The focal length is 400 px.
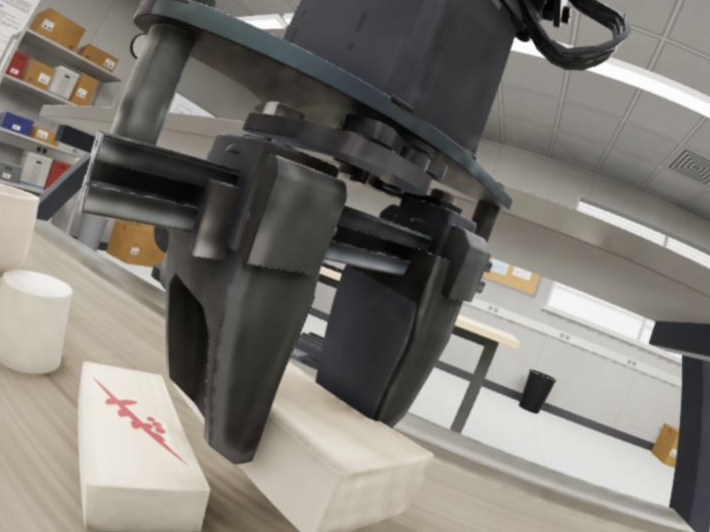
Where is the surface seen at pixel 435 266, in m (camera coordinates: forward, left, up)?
(0.080, -0.017, 0.000)

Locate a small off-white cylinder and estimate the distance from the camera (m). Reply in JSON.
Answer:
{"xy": [16, 328], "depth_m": 0.099}

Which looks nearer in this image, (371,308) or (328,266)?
(371,308)

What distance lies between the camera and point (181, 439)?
0.295 feet

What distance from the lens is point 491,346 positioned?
1.752 metres

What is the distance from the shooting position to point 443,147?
6.8 centimetres

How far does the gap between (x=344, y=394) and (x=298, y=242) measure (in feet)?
0.165

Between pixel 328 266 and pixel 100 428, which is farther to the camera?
pixel 328 266

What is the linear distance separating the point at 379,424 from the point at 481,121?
6.7 centimetres

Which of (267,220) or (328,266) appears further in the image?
(328,266)

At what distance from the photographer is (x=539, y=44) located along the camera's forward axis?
6.9 centimetres

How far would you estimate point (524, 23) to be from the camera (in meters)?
0.070

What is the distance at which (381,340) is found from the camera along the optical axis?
0.084 m

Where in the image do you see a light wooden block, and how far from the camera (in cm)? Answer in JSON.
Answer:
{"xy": [348, 459], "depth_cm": 5.8}

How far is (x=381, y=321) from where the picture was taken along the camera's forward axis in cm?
8.5

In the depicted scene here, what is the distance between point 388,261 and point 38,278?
0.430 ft

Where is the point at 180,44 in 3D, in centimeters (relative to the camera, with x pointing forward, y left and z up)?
(4.1, 2.2, 2.8)

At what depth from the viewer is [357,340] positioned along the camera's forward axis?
8.9cm

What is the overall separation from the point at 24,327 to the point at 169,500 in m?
0.084
